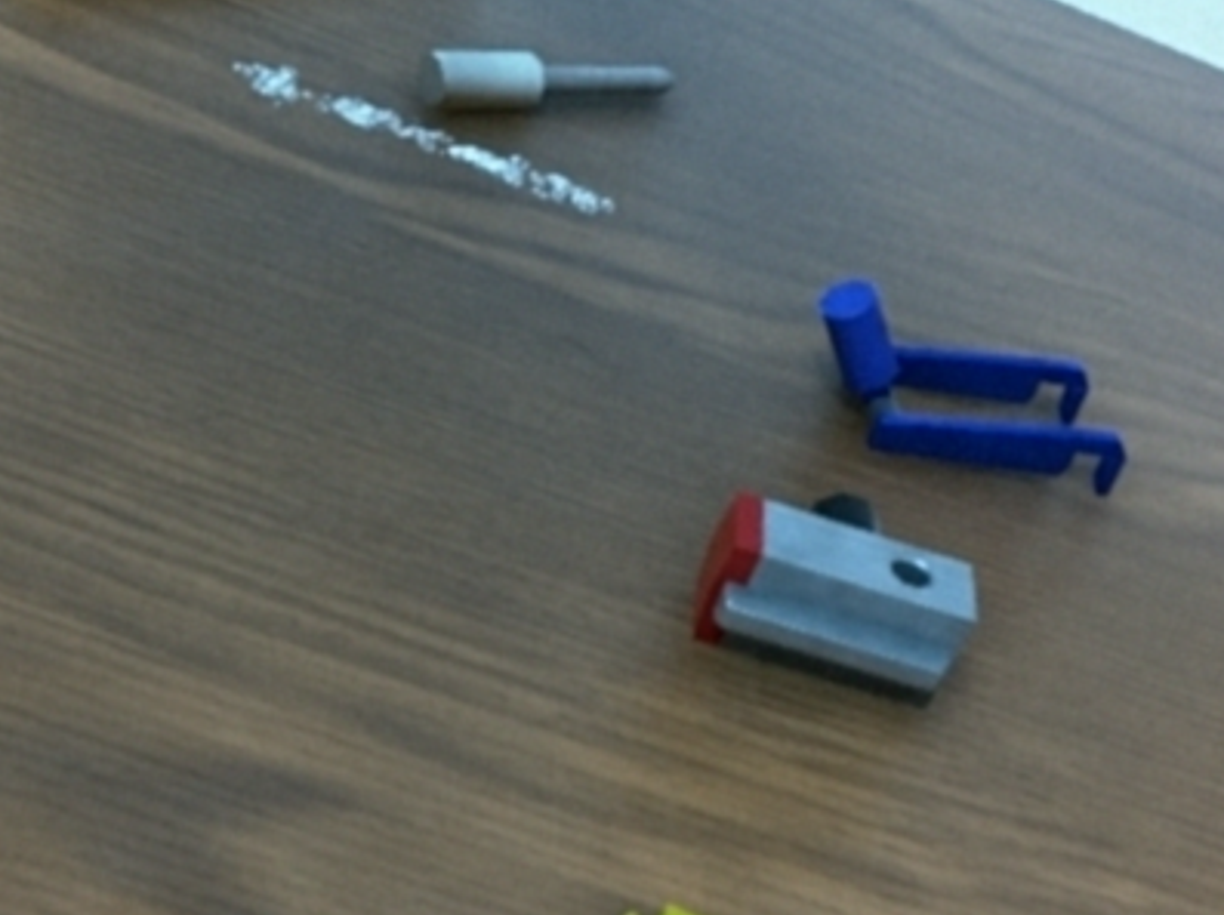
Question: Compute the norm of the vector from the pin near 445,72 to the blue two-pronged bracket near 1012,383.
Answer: Approximately 163 millimeters.

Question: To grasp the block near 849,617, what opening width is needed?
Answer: Approximately 51 millimeters.

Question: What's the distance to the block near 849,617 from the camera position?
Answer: Approximately 365 millimeters.

